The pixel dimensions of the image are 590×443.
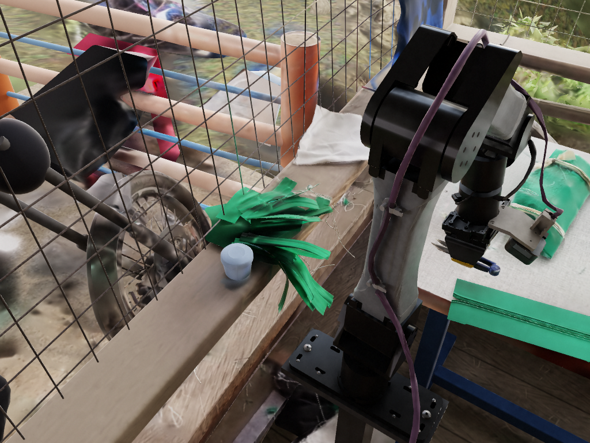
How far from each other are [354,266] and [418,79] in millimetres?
1074

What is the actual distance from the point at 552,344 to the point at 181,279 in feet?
1.792

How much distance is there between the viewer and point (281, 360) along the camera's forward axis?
1270 mm

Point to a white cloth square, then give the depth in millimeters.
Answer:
[328,136], 1026 millimeters

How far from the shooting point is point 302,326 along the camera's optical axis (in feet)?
4.412

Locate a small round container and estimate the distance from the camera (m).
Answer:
[244,257], 0.752 m

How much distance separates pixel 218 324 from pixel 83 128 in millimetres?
1485

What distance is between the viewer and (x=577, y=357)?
74.8 centimetres

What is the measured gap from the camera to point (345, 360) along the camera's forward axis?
2.136 ft

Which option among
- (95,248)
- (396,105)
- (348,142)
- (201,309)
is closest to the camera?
(396,105)

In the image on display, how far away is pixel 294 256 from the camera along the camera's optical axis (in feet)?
2.657

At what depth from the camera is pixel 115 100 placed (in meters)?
1.829

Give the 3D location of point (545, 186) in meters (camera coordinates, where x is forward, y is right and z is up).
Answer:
(0.987, 0.469, 0.066)

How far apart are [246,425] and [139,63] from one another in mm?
1152

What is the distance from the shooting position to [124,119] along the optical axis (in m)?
1.833

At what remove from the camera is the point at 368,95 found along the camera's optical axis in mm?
1150

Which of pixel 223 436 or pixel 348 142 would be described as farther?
pixel 223 436

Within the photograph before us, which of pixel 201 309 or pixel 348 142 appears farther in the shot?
pixel 348 142

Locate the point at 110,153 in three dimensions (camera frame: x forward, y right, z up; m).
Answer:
(2.035, -0.711, 0.261)

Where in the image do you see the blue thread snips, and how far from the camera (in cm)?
[493, 269], 80.1 cm
